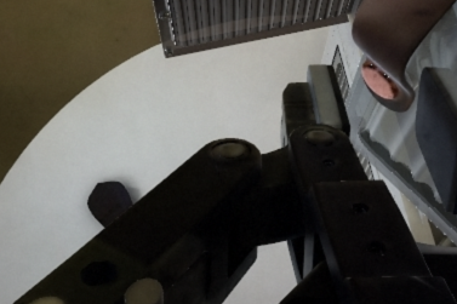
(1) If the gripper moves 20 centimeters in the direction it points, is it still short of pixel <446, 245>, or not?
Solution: yes
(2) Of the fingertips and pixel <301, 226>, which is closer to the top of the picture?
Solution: The fingertips are closer to the top edge than pixel <301, 226>.
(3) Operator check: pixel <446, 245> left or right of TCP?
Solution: Looks like right.
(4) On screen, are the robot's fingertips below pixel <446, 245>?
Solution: No.
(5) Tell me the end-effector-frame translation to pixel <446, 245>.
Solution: Move 14.0 centimeters right, 27.8 centimeters down and 28.3 centimeters forward.
